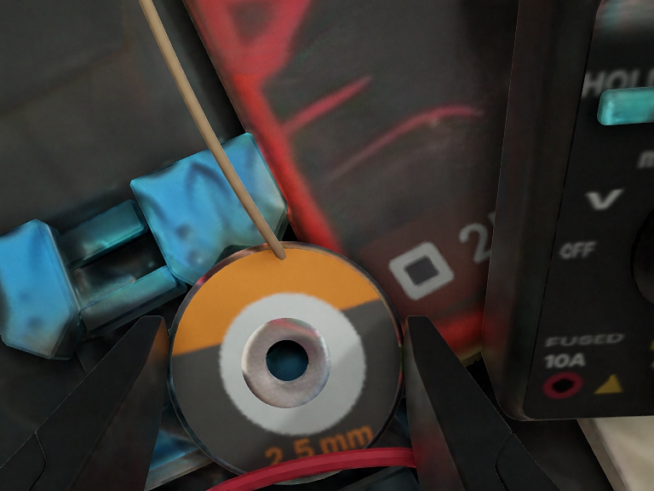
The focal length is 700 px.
Which sits in front relative to the camera, the point at [204, 103] or the desoldering wick roll at [367, 389]?
Answer:
the desoldering wick roll at [367, 389]
I wonder if the point at [297, 63] is further away from the camera than the point at [627, 308].
Answer:
yep
Camera-to-point at [274, 49] range?
Answer:
16.6cm
Compute the depth of the point at [320, 197] in camera coordinates.
Answer:
15.9cm
depth from camera for the point at [285, 178]
Answer:
16.0cm
Guess how far the point at [217, 129] is from the lens.
Answer:
18.2cm
